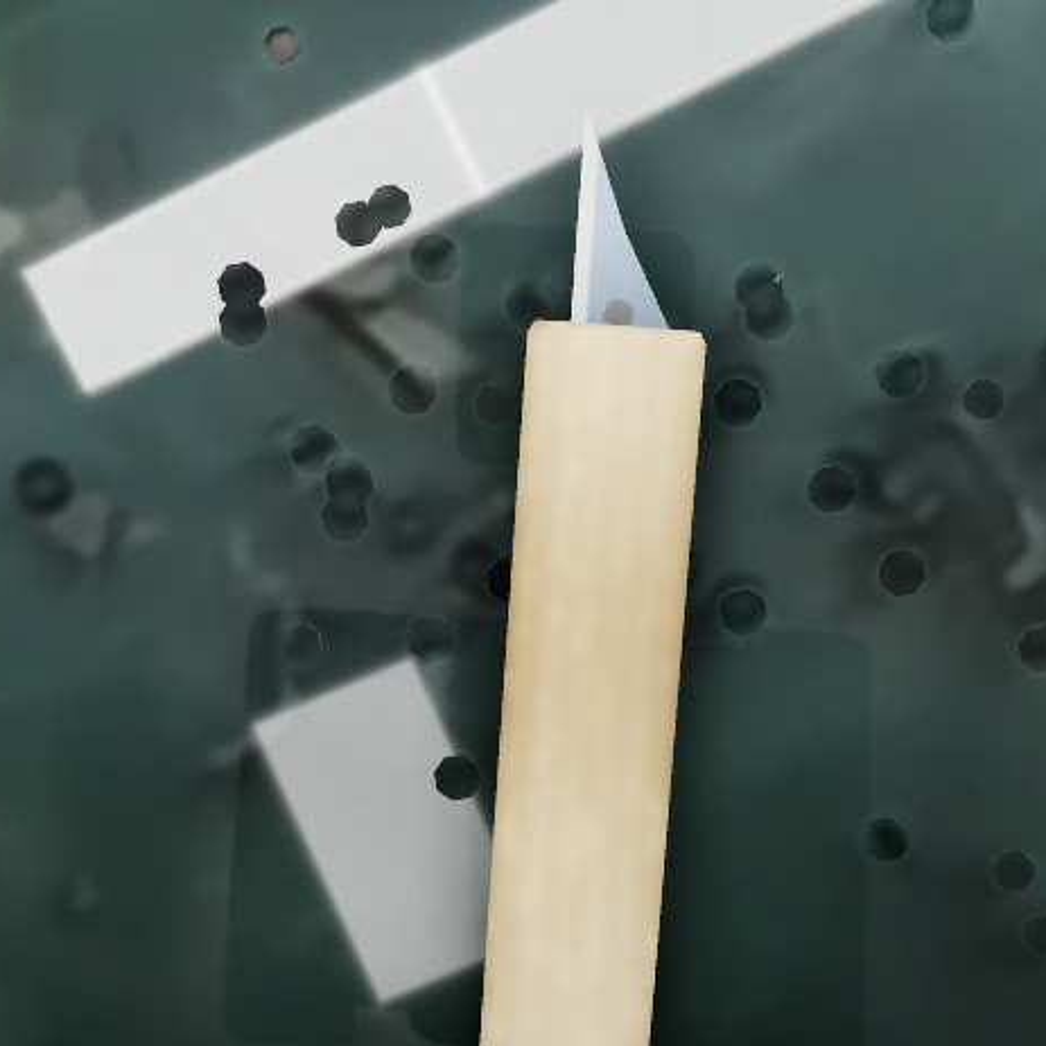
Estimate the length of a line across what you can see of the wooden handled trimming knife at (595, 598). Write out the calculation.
Actual span ≈ 1.5 cm
Edges: (510, 593), (684, 605)
Span in the image = √((684 − 510)² + (605 − 593)²) = 174 px
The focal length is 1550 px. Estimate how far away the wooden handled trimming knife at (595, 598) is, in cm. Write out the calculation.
Depth = focal length × actual span / span in the image = 1550 × 1.5 / 174 = 13.4 cm
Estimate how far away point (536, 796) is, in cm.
13.4
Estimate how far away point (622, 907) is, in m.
0.136
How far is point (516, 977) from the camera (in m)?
0.136
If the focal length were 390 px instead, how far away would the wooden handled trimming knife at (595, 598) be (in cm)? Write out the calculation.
Depth = focal length × actual span / span in the image = 390 × 1.5 / 174 = 3.4 cm
